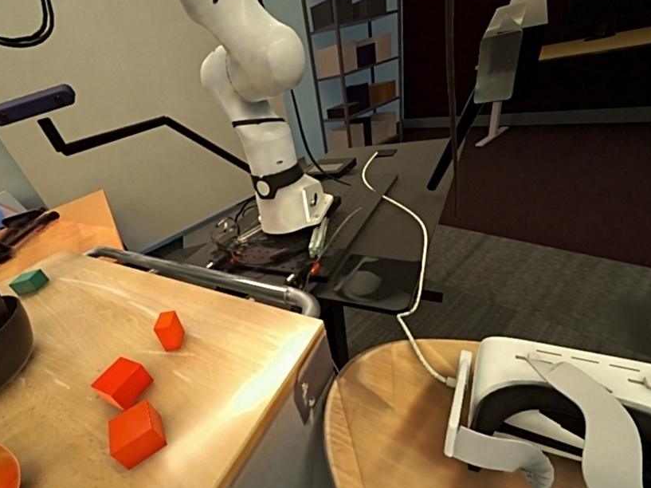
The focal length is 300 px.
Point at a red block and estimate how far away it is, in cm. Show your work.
Position in the image: (145, 423)
Endpoints: (121, 413), (149, 456)
Apparent span = sqrt((149 - 121)**2 + (456 - 413)**2) = 51 px
True span ~ 4.2 cm
Depth = focal length * true span / apparent span = 300 * 4.2 / 51 = 24.7 cm
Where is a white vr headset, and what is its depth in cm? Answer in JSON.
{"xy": [589, 395], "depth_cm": 20.2}
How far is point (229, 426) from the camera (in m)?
0.25
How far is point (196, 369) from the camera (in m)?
0.31
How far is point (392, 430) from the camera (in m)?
0.31
